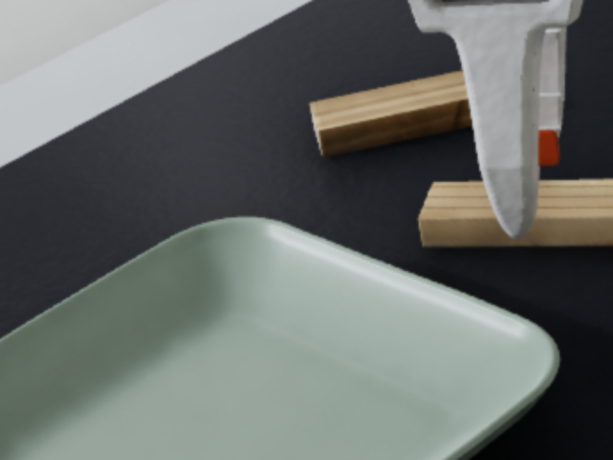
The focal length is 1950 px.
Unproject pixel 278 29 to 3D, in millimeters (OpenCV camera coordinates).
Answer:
(-10, -75, 724)

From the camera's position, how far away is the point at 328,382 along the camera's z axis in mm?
510

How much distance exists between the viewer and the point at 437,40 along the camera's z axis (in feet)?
2.27

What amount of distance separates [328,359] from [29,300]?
0.362 feet

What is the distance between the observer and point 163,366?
20.86 inches

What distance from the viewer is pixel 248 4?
754 millimetres

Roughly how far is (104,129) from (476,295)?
0.18 meters

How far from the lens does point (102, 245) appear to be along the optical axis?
605 millimetres

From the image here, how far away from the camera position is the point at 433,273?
1.828 feet

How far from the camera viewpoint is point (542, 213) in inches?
21.87

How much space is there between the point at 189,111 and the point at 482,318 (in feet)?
0.68

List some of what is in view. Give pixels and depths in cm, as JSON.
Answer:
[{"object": "light green plate", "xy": [212, 410], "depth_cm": 50.8}]

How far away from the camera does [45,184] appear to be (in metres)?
0.65

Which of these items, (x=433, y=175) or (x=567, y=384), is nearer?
(x=567, y=384)

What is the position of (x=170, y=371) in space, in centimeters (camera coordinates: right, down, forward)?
(-3.7, 3.8, 52.7)
